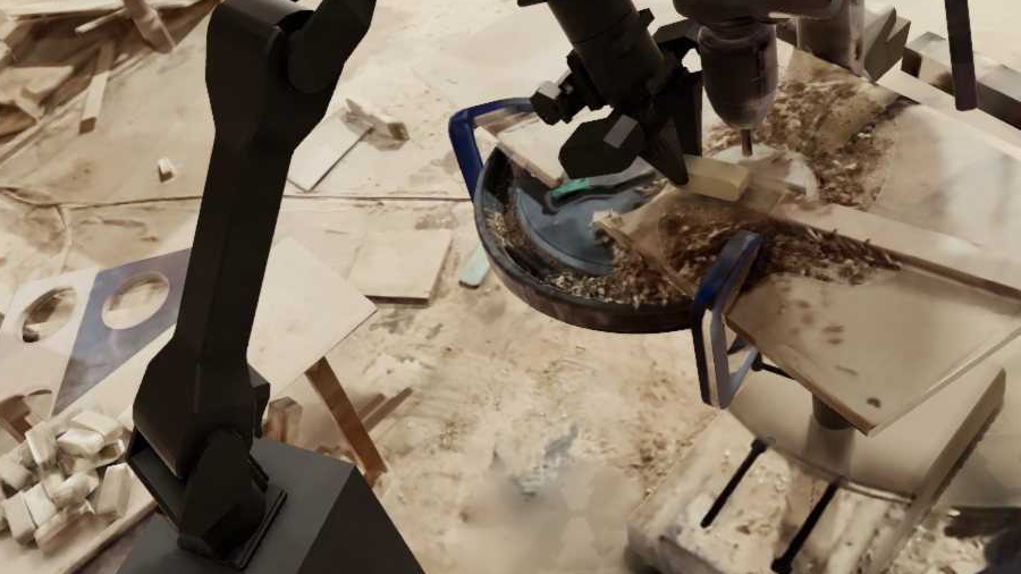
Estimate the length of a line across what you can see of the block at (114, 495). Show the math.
Real size ≈ 6.2 cm
Opposite edges: (109, 520), (121, 464)
Size in pixels = √((121 - 109)² + (520 - 464)²) = 57 px
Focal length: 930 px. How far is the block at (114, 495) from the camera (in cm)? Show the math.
Distance = focal length × real size / size in pixels = 930 × 6.2 / 57 = 101.2 cm
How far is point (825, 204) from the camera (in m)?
0.732
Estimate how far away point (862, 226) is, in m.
0.707
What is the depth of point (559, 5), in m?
0.707
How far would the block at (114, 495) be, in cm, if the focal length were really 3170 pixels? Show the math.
Distance = focal length × real size / size in pixels = 3170 × 6.2 / 57 = 344.8 cm
